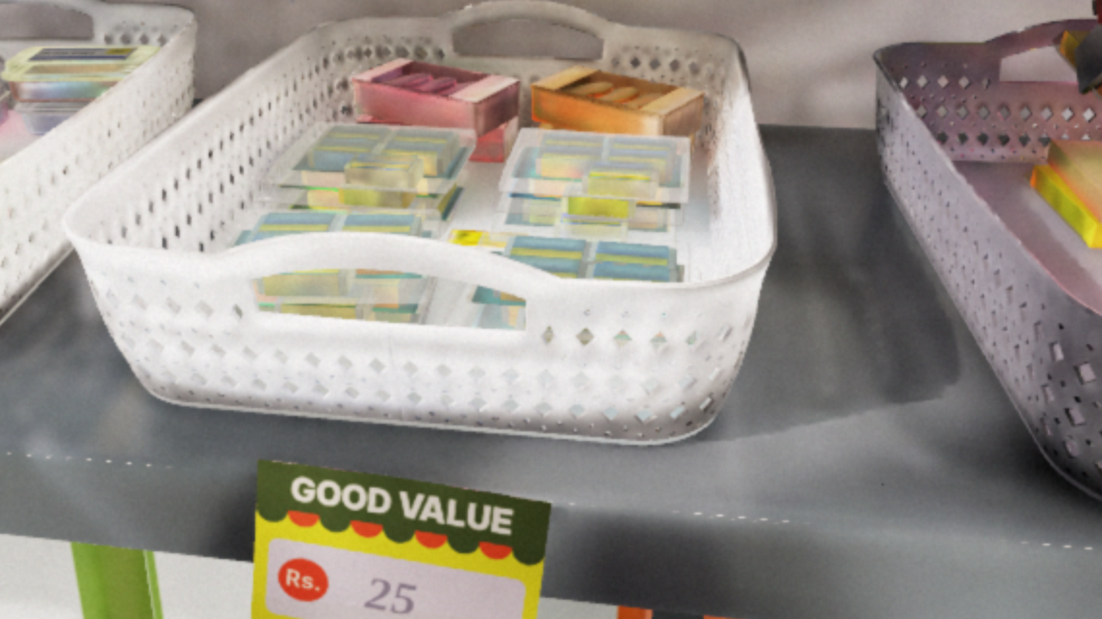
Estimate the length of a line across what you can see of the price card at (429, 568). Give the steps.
Real span ≈ 10.0 cm
Edges: (255, 539), (541, 587)
Apparent span = sqrt((541 - 255)^2 + (587 - 539)^2) = 290 px
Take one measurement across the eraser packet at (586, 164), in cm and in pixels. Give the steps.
Real span ≈ 9.1 cm
Edges: (508, 160), (689, 170)
Apparent span = sqrt((689 - 508)^2 + (170 - 160)^2) = 181 px
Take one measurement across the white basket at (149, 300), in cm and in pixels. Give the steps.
Real span ≈ 26.7 cm
Edges: (98, 180), (776, 238)
Apparent span = sqrt((776 - 98)^2 + (238 - 180)^2) = 680 px
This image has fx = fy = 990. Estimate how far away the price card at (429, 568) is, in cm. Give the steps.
Distance from the camera = focal length * real span / apparent span = 990 * 10.0 / 290 = 34.1 cm
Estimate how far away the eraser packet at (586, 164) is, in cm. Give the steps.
Distance from the camera = focal length * real span / apparent span = 990 * 9.1 / 181 = 49.8 cm
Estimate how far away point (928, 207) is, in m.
0.451
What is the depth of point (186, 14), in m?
0.641
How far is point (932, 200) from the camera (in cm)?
44.2
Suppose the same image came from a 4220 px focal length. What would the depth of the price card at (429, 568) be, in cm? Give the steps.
Distance from the camera = focal length * real span / apparent span = 4220 * 10.0 / 290 = 145.5 cm
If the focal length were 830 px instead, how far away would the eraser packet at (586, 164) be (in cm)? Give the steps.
Distance from the camera = focal length * real span / apparent span = 830 * 9.1 / 181 = 41.7 cm
